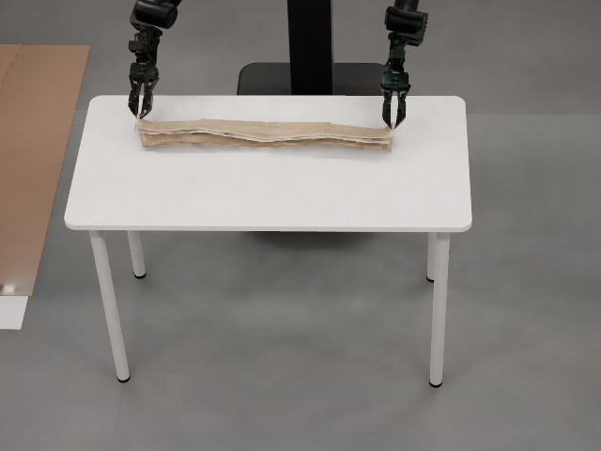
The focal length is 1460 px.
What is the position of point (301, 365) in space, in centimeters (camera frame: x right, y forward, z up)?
(0.5, 490.7, -46.9)

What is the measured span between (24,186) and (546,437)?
7.186 ft

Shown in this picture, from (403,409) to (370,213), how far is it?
2.656 feet

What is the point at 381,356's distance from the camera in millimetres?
4922

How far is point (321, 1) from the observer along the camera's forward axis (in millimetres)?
4944

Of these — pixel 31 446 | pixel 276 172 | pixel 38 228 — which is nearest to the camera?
pixel 276 172

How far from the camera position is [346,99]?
4655 millimetres

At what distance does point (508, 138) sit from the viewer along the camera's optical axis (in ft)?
18.54

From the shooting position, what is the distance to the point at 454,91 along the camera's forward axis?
19.201 feet

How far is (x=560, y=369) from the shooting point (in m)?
4.86

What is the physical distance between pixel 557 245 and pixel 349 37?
4.640 ft

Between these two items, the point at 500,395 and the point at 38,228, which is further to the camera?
the point at 38,228

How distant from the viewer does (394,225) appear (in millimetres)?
4246

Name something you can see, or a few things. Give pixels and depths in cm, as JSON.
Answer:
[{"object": "tan towel", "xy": [272, 138], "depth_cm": 447.9}]

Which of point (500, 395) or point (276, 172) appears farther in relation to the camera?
point (500, 395)

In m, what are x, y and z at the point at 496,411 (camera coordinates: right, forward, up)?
(0.638, 4.751, -0.605)

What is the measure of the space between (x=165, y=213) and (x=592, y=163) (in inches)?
77.08

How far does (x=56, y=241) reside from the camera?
5.34 m
